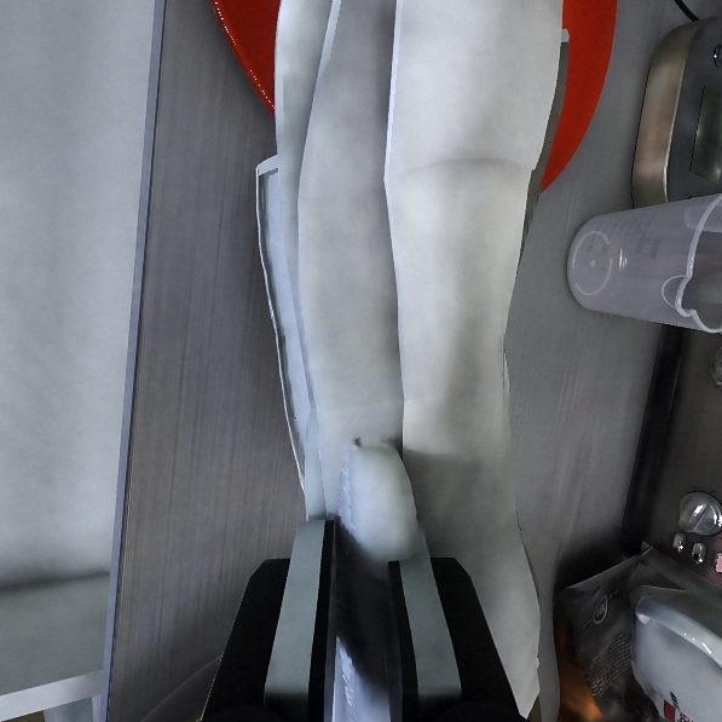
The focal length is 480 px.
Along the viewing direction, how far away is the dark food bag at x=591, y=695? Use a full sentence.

In this image, the depth of the dark food bag at x=591, y=695 is roughly 41.2cm.

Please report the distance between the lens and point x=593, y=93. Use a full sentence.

The depth of point x=593, y=93 is 29.6cm.

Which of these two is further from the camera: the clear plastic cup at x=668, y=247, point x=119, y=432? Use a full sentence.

Looking at the clear plastic cup at x=668, y=247 and point x=119, y=432, the one further back is point x=119, y=432.

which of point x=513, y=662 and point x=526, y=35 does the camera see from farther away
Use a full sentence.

Given point x=513, y=662 and point x=526, y=35, the farther one from the lens is point x=513, y=662.

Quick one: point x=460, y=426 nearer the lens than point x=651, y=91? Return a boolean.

true

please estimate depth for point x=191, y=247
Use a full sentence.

The z-distance from the camera to point x=191, y=247 is 21.3cm.

